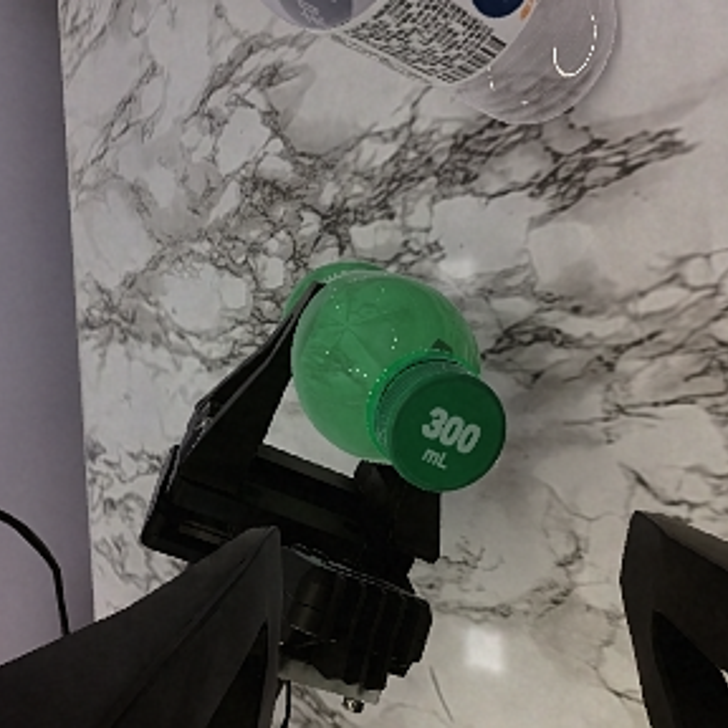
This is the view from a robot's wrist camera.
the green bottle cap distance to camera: 5.9 inches
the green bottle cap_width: 1.2 inches
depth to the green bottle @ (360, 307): 7.5 inches
